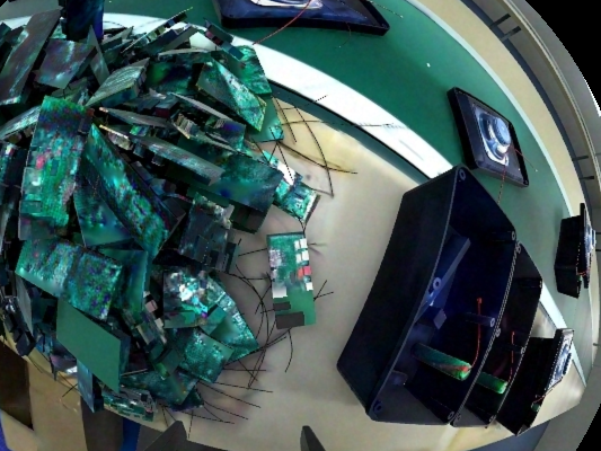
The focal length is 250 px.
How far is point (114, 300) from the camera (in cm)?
12.2
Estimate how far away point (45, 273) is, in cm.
10.8
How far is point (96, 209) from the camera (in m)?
0.118
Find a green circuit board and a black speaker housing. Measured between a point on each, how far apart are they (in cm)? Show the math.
Green circuit board: at (295, 267), depth ~ 20.5 cm
Black speaker housing: at (478, 147), depth ~ 25.9 cm
Offset in the image plane ~ 34.5 cm
Depth offset = 25.9 - 20.5 = 5.4 cm
Total distance = sqrt(offset in the image plane**2 + depth offset**2) = sqrt(34.5**2 + 5.4**2) = 34.9 cm
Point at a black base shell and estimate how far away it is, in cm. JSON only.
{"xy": [433, 324], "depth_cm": 21.4}
